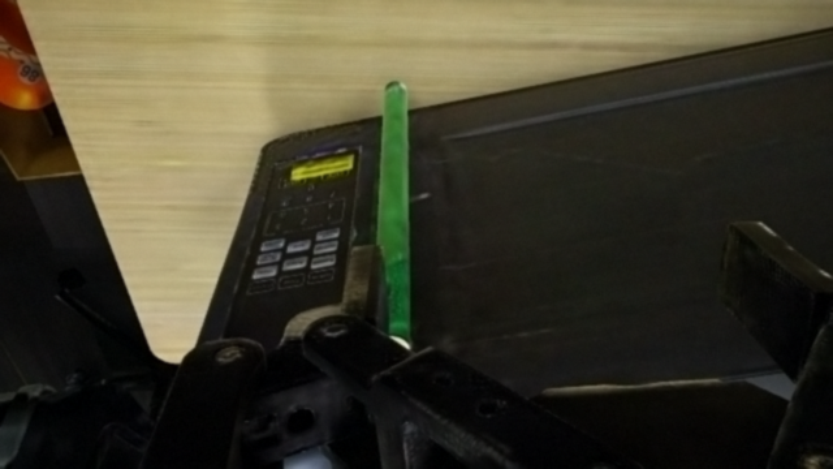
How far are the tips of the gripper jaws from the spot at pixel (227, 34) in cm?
30.2cm
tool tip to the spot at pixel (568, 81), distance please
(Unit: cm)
26.0cm
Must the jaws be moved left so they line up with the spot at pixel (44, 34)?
yes
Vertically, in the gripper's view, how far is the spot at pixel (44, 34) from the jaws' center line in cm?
up: 3.3cm
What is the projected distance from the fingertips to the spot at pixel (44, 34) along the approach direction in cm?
25.7cm
